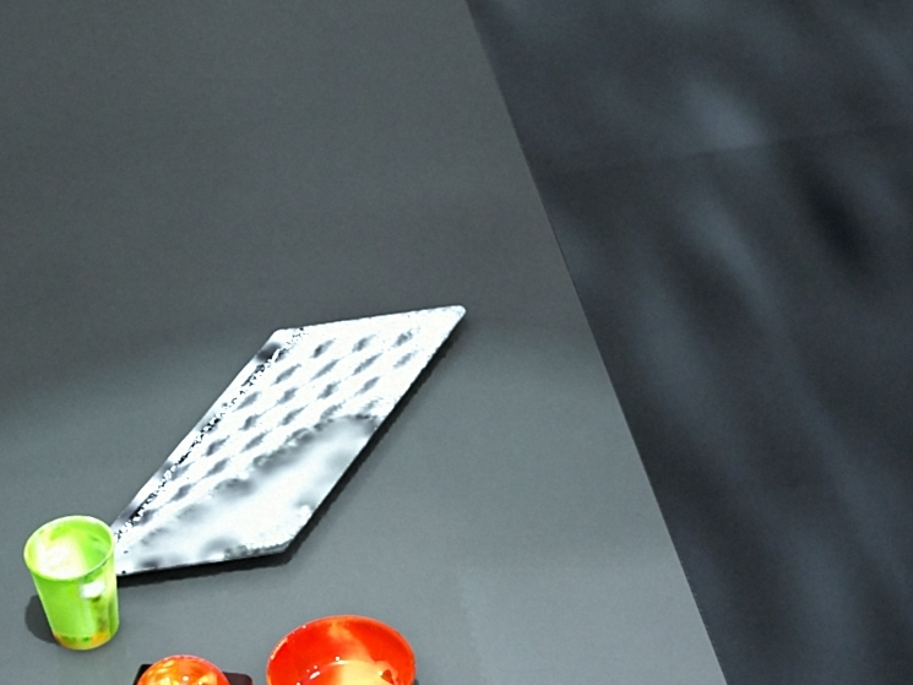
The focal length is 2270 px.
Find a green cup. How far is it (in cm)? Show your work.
Location: (74, 545)
Edges: (68, 517), (74, 649)
Span in the image = √((74 − 68)² + (649 − 517)²) = 132 px
Actual span ≈ 13.2 cm
Distance from the camera = focal length × actual span ÷ span in the image = 2270 × 13.2 ÷ 132 = 227.0 cm
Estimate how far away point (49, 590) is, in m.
2.21
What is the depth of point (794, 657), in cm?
341.2
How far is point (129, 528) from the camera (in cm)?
236.3
